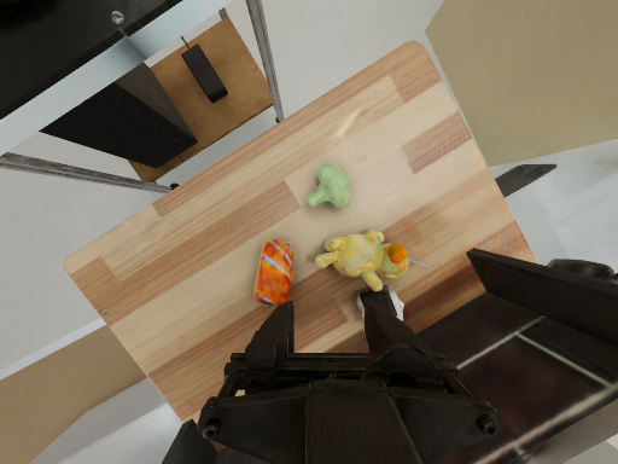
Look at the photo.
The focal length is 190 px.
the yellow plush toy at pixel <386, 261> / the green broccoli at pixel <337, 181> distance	7.8 cm
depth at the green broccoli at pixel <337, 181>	15.0 cm
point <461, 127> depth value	17.8 cm
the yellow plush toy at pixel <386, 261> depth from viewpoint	16.0 cm
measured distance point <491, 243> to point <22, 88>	42.5 cm
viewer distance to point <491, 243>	18.9 cm
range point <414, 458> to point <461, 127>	23.3 cm
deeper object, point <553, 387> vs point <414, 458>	point <553, 387>
